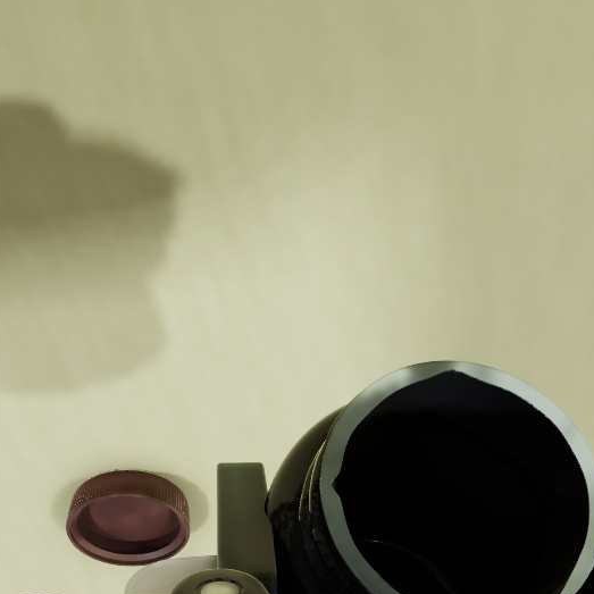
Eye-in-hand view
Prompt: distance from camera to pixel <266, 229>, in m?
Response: 0.275 m

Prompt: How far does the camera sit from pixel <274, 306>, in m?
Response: 0.293 m

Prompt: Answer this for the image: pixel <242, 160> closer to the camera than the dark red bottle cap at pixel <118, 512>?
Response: yep

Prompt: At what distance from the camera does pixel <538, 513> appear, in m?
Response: 0.145 m

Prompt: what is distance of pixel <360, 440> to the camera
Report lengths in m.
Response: 0.142 m

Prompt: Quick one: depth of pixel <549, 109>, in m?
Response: 0.254 m

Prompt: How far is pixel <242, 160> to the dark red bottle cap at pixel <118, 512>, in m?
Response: 0.150 m

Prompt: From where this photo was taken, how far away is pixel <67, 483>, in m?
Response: 0.343 m

